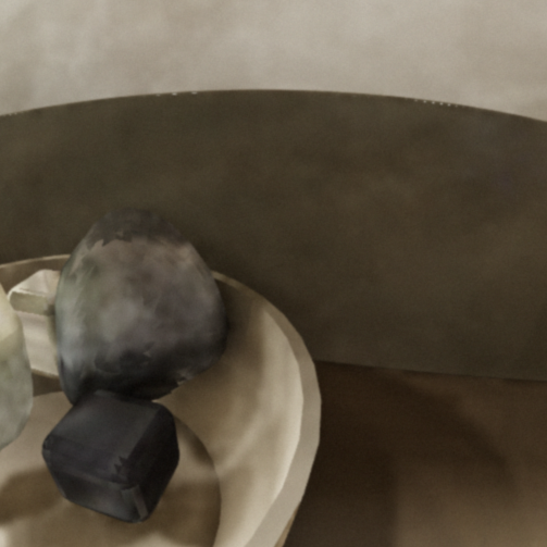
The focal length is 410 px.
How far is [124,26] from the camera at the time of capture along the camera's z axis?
141 mm

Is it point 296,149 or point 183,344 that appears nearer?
point 183,344

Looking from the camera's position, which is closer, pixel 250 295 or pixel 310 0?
pixel 250 295

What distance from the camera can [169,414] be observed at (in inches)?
2.65

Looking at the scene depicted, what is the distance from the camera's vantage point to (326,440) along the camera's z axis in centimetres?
12.1

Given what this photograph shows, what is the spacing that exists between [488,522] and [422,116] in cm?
12.3

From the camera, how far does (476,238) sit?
13.0cm

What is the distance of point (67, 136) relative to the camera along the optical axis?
0.144 meters

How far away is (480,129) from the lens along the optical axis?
0.382 ft

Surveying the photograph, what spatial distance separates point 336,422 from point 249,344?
2.00 inches

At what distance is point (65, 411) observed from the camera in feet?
0.375

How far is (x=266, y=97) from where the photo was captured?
12.6 centimetres

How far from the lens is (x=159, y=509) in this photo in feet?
0.284

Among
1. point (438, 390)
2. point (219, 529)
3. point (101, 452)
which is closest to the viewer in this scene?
point (101, 452)

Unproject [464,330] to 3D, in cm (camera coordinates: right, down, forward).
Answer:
(7.3, 2.1, 14.4)

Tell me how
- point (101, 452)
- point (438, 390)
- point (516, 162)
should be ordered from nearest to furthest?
point (101, 452)
point (516, 162)
point (438, 390)

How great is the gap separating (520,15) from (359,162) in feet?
0.293

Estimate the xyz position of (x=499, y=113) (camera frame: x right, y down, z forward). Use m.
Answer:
(0.074, -0.052, 0.113)

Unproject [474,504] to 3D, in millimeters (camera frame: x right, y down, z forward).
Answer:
(59, 65, 95)

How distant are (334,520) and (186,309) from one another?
6.7 cm

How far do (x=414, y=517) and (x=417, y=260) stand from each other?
0.084 meters

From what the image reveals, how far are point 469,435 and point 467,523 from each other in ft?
0.121

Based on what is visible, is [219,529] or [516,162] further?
[516,162]
